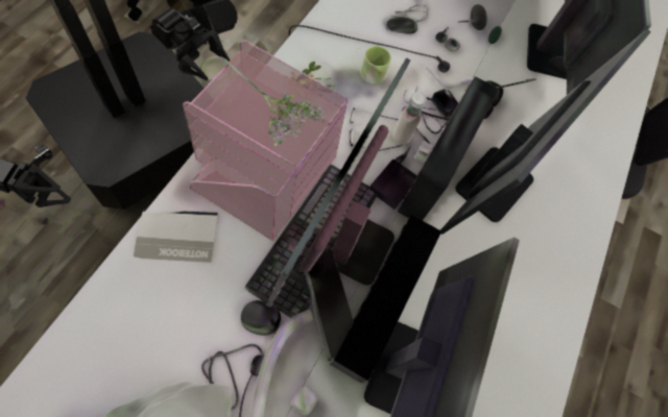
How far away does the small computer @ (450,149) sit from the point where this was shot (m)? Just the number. 1.2
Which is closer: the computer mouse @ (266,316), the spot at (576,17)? computer mouse @ (266,316)
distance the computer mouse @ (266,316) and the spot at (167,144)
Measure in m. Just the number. 1.0
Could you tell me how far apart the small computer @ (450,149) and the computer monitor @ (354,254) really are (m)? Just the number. 0.4
